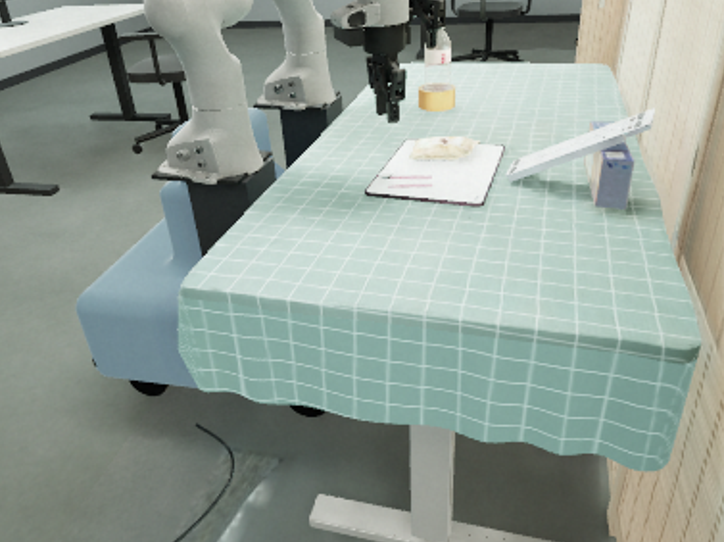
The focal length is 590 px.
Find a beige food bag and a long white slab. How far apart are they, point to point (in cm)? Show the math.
Beige food bag: pixel (463, 147), depth ~ 121.6 cm
Long white slab: pixel (521, 168), depth ~ 110.7 cm
Gap in the image plane ~ 10.5 cm
Depth gap = 121.6 - 110.7 = 10.9 cm
Distance = sqrt(gap in the image plane**2 + depth gap**2) = sqrt(10.5**2 + 10.9**2) = 15.1 cm
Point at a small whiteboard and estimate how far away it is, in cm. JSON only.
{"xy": [486, 158], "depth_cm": 122.3}
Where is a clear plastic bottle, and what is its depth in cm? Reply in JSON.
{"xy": [434, 68], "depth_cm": 150.1}
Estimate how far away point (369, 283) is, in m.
0.853
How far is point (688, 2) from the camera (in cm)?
103.4
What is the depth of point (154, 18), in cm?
102.2
